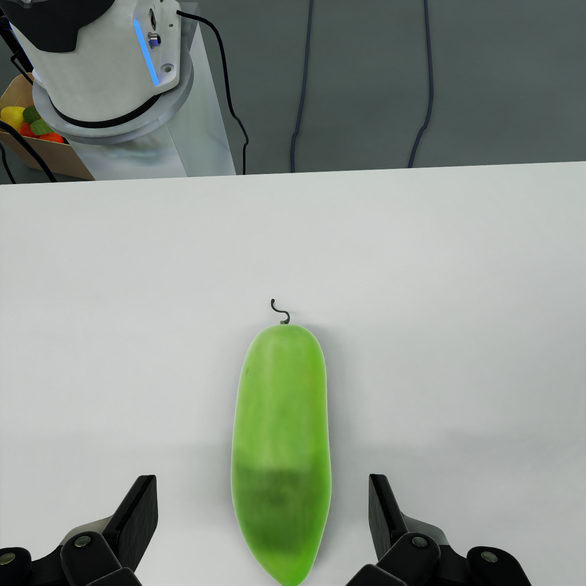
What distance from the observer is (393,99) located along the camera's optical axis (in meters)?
1.367

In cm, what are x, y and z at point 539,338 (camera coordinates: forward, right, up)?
(27.3, 15.5, -2.9)

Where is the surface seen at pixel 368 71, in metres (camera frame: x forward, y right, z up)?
(1.420, 0.246, 0.723)

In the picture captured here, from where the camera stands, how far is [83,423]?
26.3cm

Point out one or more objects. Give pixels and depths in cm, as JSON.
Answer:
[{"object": "green elongated vegetable", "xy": [289, 546], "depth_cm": 20.0}]

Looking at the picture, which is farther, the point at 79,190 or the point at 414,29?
the point at 414,29

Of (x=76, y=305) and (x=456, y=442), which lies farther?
(x=76, y=305)

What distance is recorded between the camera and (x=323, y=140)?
131.3cm

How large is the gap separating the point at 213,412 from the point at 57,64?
42.2 cm

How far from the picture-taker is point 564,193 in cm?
31.4

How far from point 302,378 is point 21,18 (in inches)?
17.57

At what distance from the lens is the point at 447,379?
0.869ft

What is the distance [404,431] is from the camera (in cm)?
25.4

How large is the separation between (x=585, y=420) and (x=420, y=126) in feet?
4.050

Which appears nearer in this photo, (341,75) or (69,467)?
(69,467)

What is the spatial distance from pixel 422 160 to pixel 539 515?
1.178 m

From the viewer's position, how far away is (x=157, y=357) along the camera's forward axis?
27.8 centimetres

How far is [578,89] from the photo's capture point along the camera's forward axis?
1353mm
